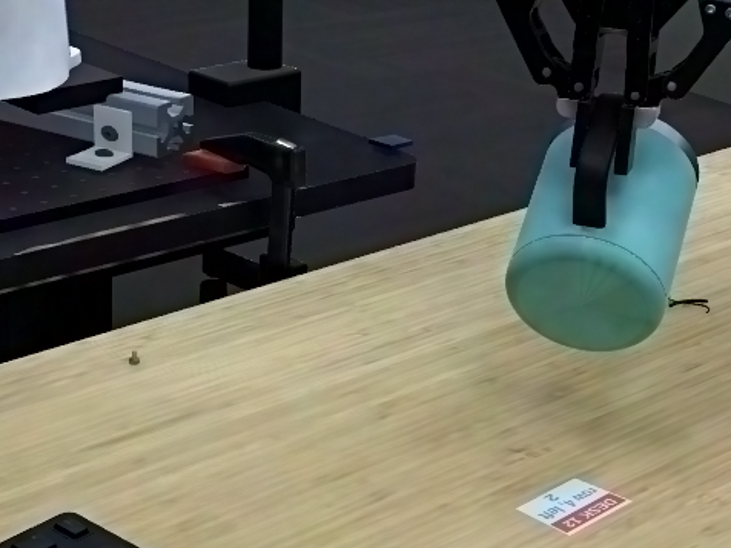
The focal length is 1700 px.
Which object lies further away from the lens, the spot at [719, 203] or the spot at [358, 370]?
spot at [719, 203]
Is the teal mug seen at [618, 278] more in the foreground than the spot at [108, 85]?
yes
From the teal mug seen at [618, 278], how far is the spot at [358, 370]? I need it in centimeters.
20.0
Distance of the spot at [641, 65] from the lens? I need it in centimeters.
90.4
